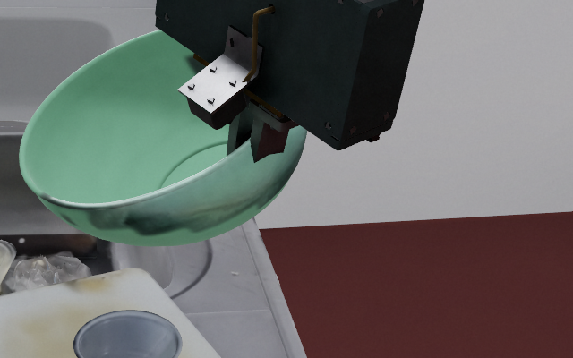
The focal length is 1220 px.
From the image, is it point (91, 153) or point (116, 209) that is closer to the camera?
point (116, 209)

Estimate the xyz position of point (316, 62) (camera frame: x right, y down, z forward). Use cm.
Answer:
(1.5, -5.9, 61.8)

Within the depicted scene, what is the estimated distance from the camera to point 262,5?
634 millimetres

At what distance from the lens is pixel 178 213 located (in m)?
0.688

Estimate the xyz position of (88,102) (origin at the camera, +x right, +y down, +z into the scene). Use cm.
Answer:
(-13.4, -5.2, 82.3)

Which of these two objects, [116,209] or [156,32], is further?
[156,32]

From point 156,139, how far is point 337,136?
241 mm

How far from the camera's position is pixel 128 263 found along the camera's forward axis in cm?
129.8

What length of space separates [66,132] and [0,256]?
1.573 feet

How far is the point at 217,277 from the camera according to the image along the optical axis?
1065 mm

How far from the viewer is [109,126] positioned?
0.829 meters

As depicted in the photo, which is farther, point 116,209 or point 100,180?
point 100,180

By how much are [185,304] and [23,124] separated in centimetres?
37.3

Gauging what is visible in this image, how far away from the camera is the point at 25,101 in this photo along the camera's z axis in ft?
5.303

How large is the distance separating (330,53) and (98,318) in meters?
0.301

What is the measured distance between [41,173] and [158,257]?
38.9 cm

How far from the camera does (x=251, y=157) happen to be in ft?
2.273

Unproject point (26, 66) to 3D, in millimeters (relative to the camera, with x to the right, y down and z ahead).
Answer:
(-342, -148, 1599)

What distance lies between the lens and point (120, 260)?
130.8 centimetres

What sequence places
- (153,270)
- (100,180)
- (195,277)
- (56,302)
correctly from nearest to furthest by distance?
(100,180) < (56,302) < (195,277) < (153,270)

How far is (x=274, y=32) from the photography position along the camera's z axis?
634 mm

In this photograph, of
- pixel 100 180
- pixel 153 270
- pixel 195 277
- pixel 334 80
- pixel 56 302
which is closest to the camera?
pixel 334 80

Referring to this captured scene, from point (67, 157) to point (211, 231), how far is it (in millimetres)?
140
